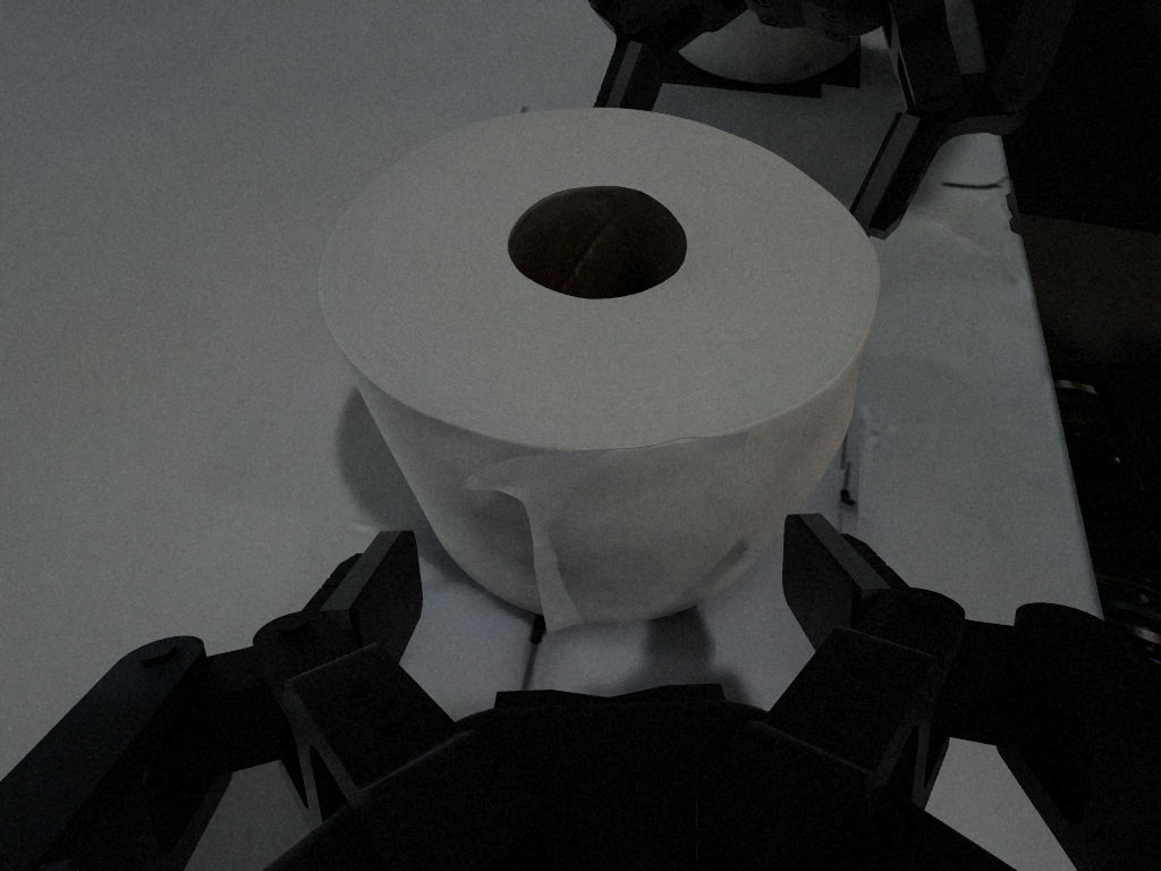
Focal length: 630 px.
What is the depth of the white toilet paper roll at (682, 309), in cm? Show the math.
Real span ≈ 12.9 cm
Edge pixels: (398, 463), (853, 217)
Span in the image = √((853 − 398)² + (463 − 217)²) = 517 px
Distance = focal length × real span ÷ span in the image = 630 × 12.9 ÷ 517 = 15.7 cm
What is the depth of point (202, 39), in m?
0.447
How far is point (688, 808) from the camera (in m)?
0.066
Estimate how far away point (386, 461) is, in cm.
24.4
